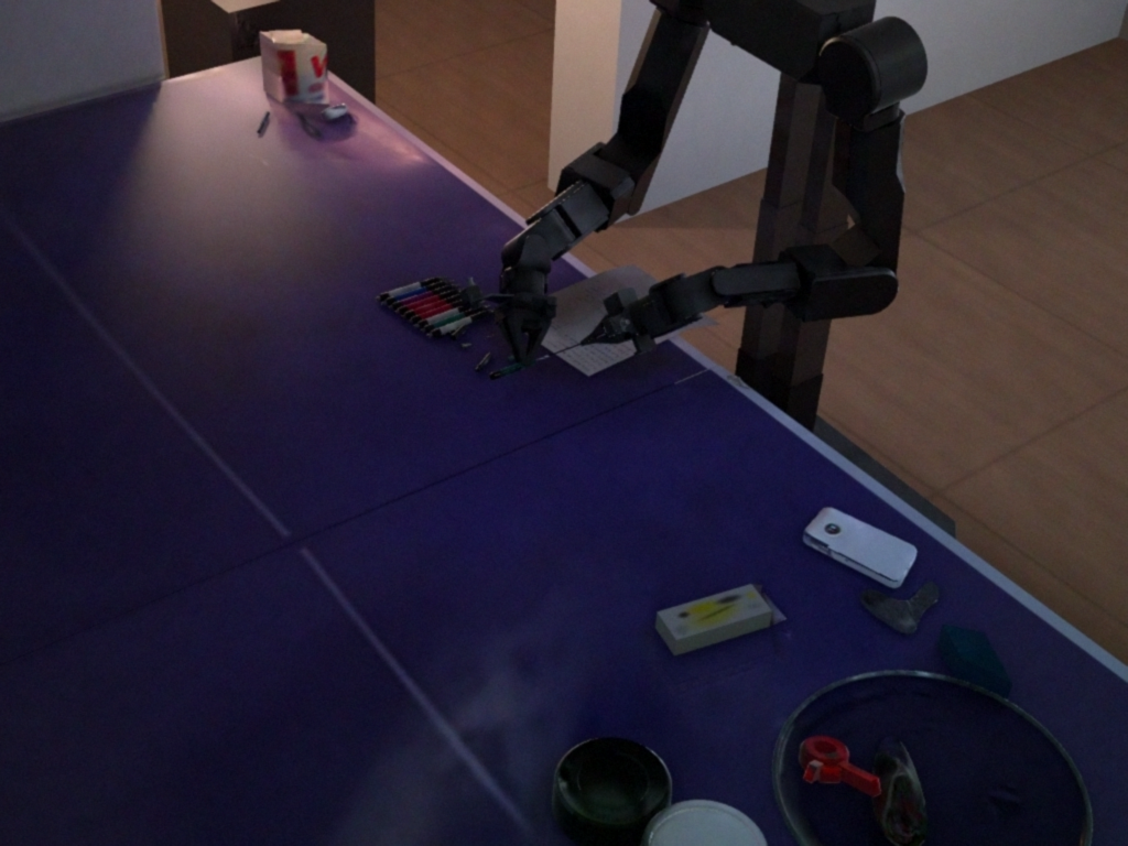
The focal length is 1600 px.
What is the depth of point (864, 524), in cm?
227.3
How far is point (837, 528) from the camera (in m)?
2.264
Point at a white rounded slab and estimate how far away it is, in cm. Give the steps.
Pixel: (866, 554)
Opposite edges: (811, 521), (908, 569)
Span in the image = sqrt((908 - 811)**2 + (569 - 521)**2) = 108 px
Physical span ~ 15.3 cm
Distance = focal length * physical span / span in the image = 1600 * 15.3 / 108 = 226.7 cm
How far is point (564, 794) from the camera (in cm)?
182.8
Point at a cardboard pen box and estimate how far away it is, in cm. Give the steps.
Pixel: (686, 620)
Opposite edges: (712, 596), (726, 639)
Span in the image = sqrt((726 - 712)**2 + (639 - 596)**2) = 45 px
Physical span ~ 6.1 cm
Distance = focal length * physical span / span in the image = 1600 * 6.1 / 45 = 216.9 cm
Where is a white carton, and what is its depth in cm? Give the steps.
Pixel: (296, 53)
Opposite edges: (292, 31), (295, 102)
Span in the image = sqrt((295 - 292)**2 + (102 - 31)**2) = 71 px
Physical span ~ 14.3 cm
Distance = focal length * physical span / span in the image = 1600 * 14.3 / 71 = 322.3 cm
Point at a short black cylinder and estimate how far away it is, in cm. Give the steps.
Pixel: (616, 770)
Opposite edges: (552, 791), (671, 791)
Span in the image = 671 - 552 = 119 px
Physical span ~ 13.6 cm
Distance = focal length * physical span / span in the image = 1600 * 13.6 / 119 = 182.9 cm
